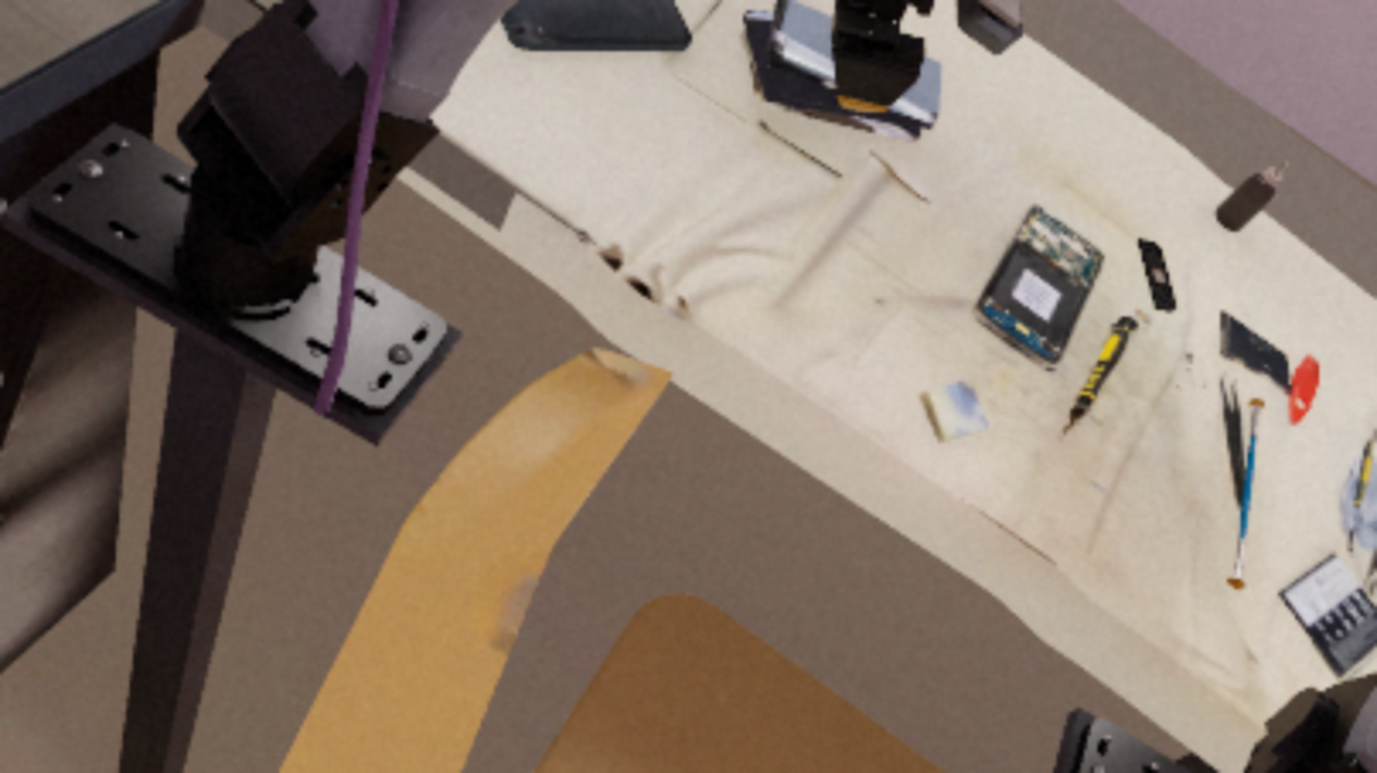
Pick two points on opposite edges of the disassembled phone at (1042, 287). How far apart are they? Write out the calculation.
Actual size: about 7.4 cm
Edge pixels: (995, 264), (1083, 308)
Apparent size = sqrt((1083 - 995)^2 + (308 - 264)^2) = 98 px
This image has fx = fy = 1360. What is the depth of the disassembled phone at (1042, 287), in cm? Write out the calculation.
Distance from the camera = focal length * actual size / apparent size = 1360 * 7.4 / 98 = 102.7 cm
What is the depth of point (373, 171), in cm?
62.2
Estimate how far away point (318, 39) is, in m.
0.60
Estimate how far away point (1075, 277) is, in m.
0.99
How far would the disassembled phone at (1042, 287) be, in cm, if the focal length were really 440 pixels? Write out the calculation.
Distance from the camera = focal length * actual size / apparent size = 440 * 7.4 / 98 = 33.2 cm
